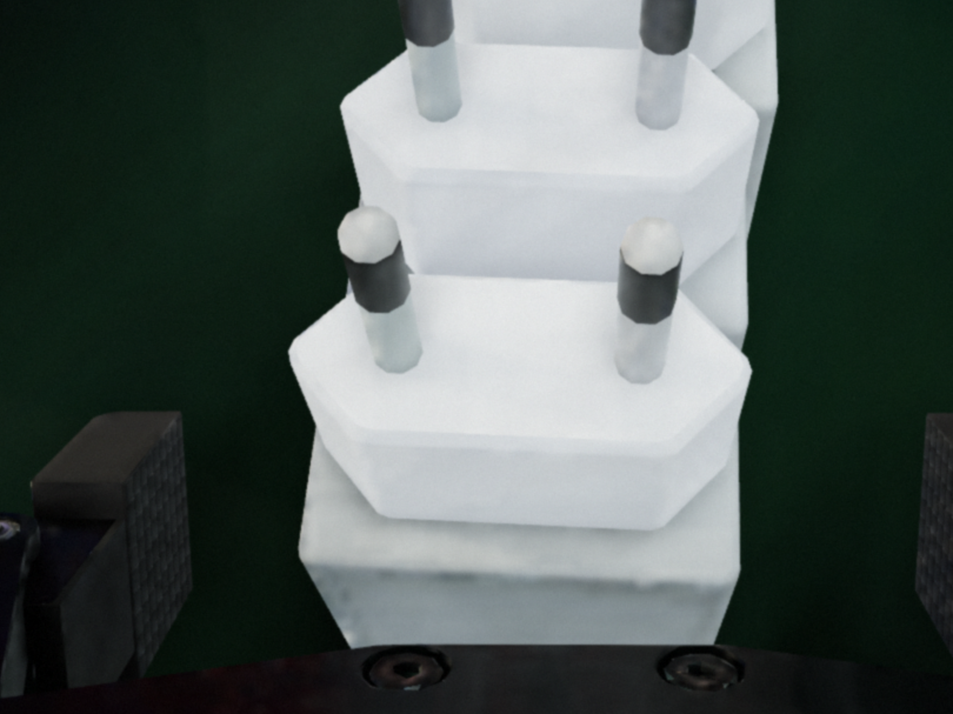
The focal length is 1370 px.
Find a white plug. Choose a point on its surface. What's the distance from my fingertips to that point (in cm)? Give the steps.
Where the fingertips would meet: at (553, 509), depth ≈ 12.8 cm
White plug: at (473, 453), depth ≈ 10.1 cm
Forward = object depth − fingertip depth = 10.1 − 12.8 = -2.7 cm
Right of the fingertips ≈ -0.6 cm
Down from the fingertips ≈ -0.9 cm
Total distance = √(forward² + right² + down²) = √((-2.7)² + (-0.6)² + (-0.9)²) = 2.9 cm
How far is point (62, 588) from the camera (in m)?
0.099
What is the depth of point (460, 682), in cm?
7.4
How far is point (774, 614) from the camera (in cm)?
16.0
